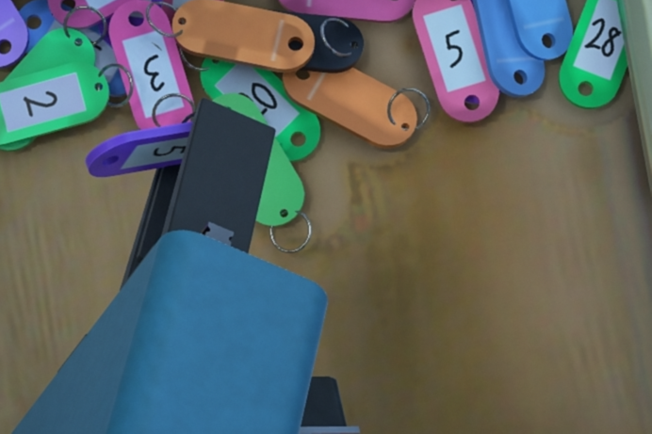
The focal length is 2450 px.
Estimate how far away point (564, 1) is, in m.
0.847
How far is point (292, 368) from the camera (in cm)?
60.1
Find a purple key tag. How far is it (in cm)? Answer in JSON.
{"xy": [166, 153], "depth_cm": 71.1}
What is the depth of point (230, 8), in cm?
84.2
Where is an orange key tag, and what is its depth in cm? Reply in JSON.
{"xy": [225, 23], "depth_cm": 83.9}
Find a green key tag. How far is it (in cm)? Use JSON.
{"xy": [24, 108], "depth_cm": 83.3}
